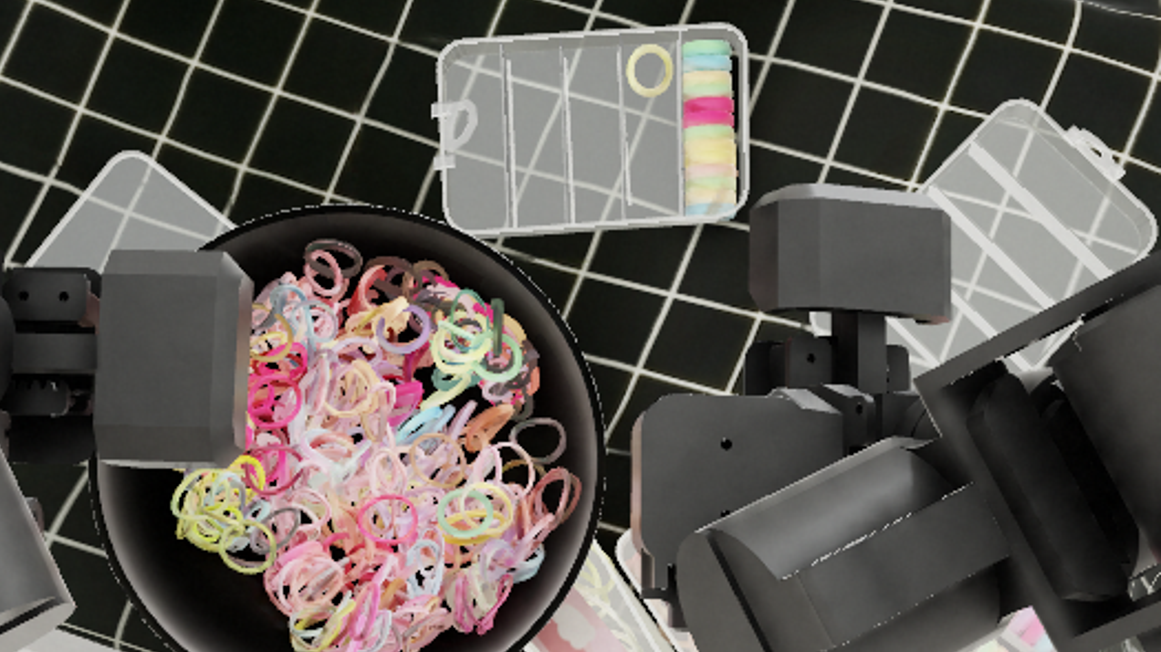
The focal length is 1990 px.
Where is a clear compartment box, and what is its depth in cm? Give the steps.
Location: (611, 164)
Opposite edges: (585, 31), (598, 229)
Span in pixels = √((598 − 585)² + (229 − 31)²) = 198 px
Actual span ≈ 7.9 cm
Distance = focal length × actual span / span in pixels = 1990 × 7.9 / 198 = 79.4 cm
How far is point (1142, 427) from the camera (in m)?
0.438
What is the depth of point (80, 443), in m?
0.592
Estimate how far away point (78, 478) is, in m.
0.772
